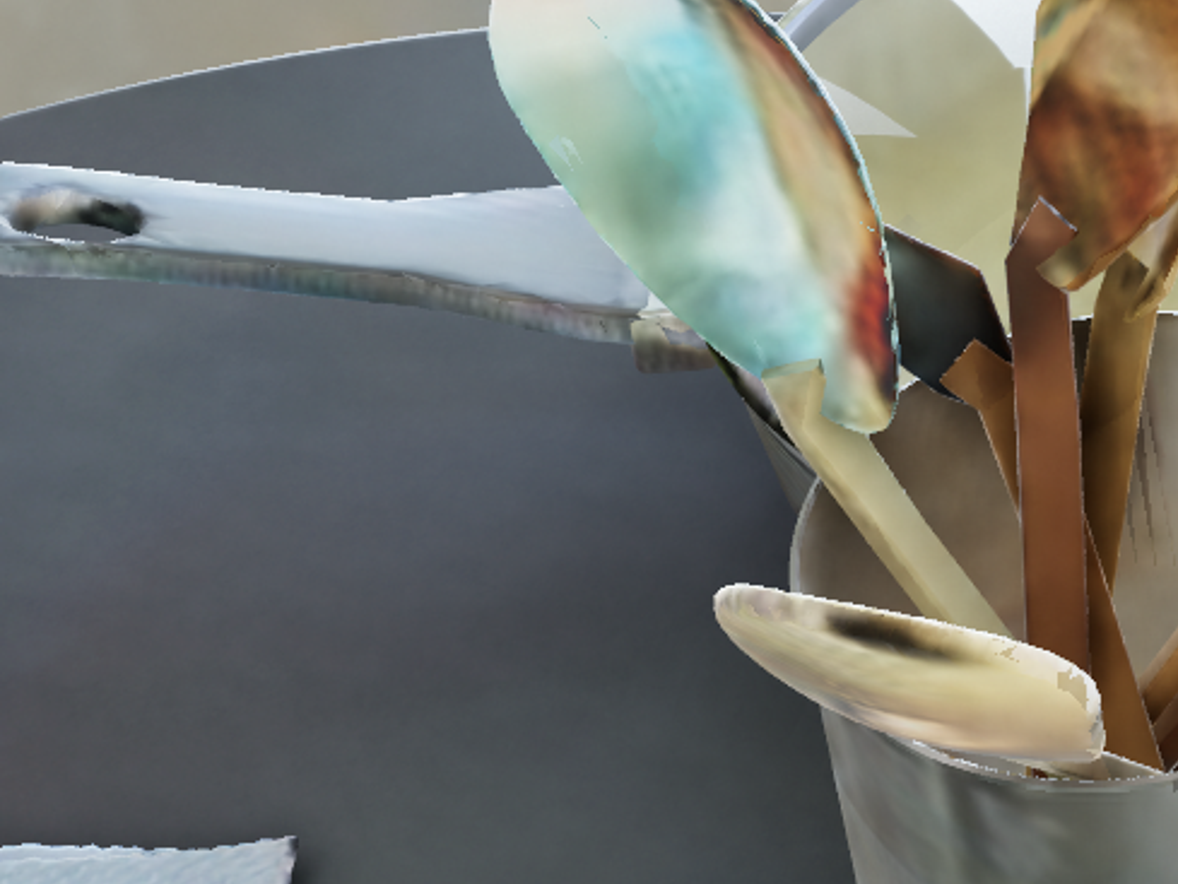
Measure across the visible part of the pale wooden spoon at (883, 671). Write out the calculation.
Physical size ≈ 6.5 cm
Edges: (727, 634), (1102, 724)
Apparent size = √((1102 − 727)² + (724 − 634)²) = 386 px
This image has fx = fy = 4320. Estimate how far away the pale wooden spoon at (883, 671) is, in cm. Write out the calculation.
Depth = focal length × physical size / apparent size = 4320 × 6.5 / 386 = 72.7 cm
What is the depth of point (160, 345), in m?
1.16
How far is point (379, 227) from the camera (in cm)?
105.6
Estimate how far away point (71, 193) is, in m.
1.06
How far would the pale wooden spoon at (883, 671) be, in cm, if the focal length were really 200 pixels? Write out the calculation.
Depth = focal length × physical size / apparent size = 200 × 6.5 / 386 = 3.4 cm
